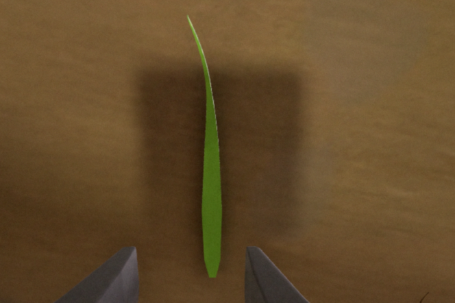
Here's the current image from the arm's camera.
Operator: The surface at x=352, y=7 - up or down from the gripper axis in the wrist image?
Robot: up
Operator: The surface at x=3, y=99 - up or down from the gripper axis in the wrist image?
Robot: up
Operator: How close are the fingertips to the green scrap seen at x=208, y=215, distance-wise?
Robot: 1 inch
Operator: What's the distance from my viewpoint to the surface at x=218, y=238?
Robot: 5 inches
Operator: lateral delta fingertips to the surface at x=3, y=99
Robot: left by 2 inches
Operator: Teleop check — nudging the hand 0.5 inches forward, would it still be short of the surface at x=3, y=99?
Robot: yes
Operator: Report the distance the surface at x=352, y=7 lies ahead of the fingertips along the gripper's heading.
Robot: 1 inch
